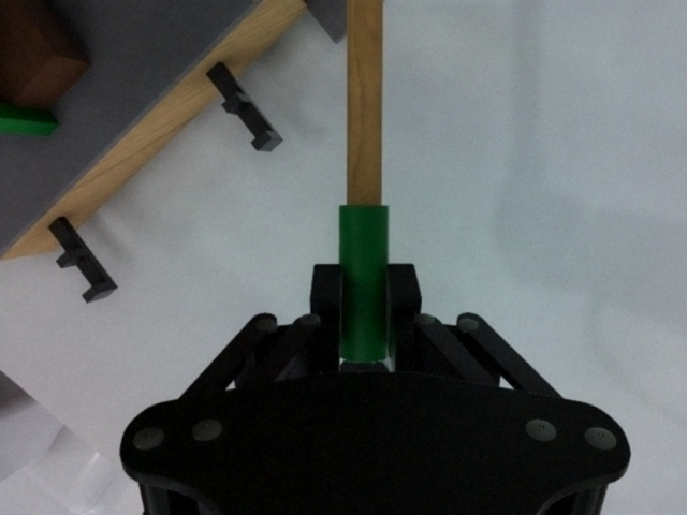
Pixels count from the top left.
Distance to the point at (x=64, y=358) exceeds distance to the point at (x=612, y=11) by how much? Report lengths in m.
0.08 meters
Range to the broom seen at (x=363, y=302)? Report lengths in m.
0.17 meters
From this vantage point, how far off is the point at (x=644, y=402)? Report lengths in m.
0.27 meters
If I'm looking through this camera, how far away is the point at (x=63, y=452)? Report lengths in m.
0.81 meters
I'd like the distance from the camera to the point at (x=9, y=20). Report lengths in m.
0.25 meters
